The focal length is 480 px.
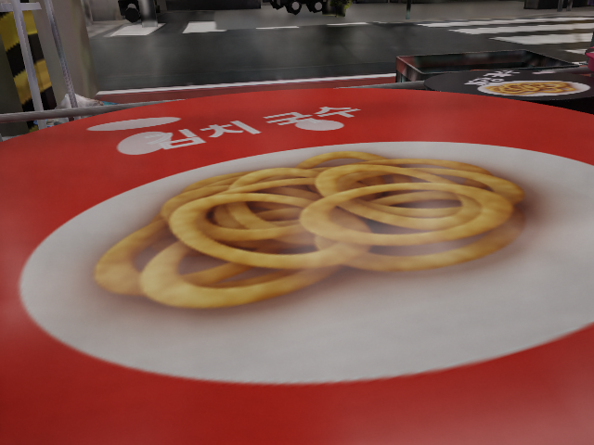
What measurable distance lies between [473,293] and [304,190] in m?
0.03

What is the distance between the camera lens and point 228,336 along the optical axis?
1.31 inches

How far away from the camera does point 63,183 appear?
0.06m

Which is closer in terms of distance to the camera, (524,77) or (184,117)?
(184,117)

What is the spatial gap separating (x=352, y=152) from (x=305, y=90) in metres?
0.05

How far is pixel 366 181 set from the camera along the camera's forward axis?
5.9 centimetres

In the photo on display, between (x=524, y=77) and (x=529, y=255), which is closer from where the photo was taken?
(x=529, y=255)

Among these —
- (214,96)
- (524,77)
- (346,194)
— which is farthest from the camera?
(524,77)

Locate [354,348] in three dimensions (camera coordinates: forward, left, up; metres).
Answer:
(0.032, -0.004, -0.008)

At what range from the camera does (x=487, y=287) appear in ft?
0.12

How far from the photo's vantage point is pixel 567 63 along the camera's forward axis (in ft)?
4.36

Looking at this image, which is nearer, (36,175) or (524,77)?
(36,175)

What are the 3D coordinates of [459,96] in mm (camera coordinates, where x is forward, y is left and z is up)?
(102, -35, 27)

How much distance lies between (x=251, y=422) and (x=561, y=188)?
0.05 m

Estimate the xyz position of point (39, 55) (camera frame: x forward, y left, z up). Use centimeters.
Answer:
(168.5, 90.9, 59.1)

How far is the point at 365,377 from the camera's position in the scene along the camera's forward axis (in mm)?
29

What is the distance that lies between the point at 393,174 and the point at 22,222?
4.4 centimetres

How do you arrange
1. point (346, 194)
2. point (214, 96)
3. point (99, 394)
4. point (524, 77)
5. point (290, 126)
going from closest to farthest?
point (99, 394), point (346, 194), point (290, 126), point (214, 96), point (524, 77)

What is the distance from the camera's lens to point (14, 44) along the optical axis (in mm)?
1612

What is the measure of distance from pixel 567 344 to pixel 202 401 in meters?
0.02

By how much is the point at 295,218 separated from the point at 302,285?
0.042ft

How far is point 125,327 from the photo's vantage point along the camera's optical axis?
1.36 inches

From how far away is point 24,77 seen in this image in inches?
65.49
